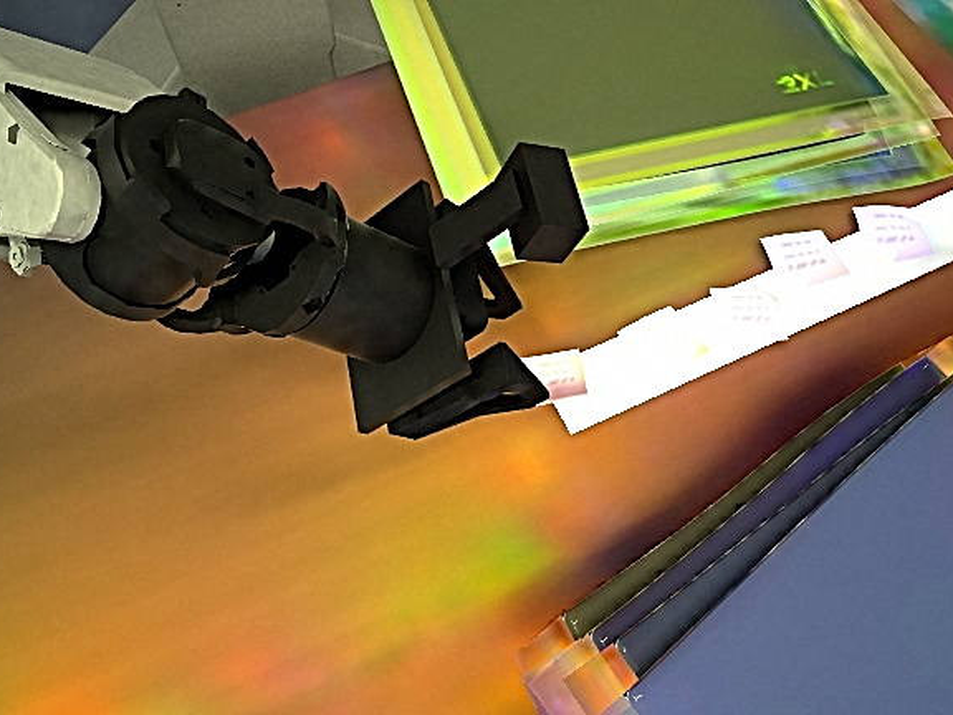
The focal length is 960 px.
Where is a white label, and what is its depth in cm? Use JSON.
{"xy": [755, 315], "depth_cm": 60.2}
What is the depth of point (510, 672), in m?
0.505
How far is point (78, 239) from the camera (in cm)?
32.2
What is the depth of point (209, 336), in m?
0.604
